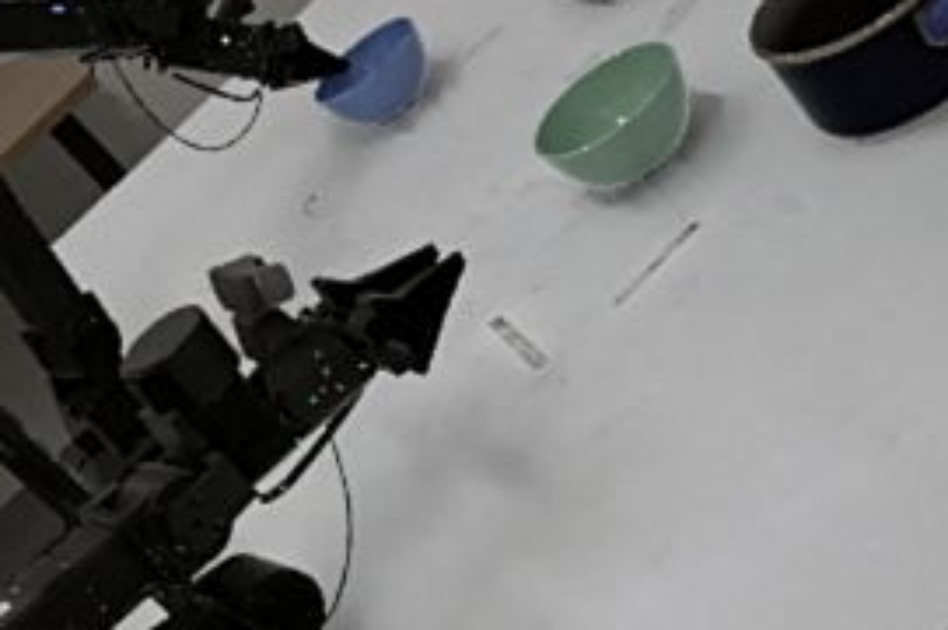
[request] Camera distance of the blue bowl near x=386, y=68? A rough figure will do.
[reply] 1.7 m
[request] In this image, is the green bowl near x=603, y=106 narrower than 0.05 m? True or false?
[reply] false
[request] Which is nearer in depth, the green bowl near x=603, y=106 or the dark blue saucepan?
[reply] the dark blue saucepan
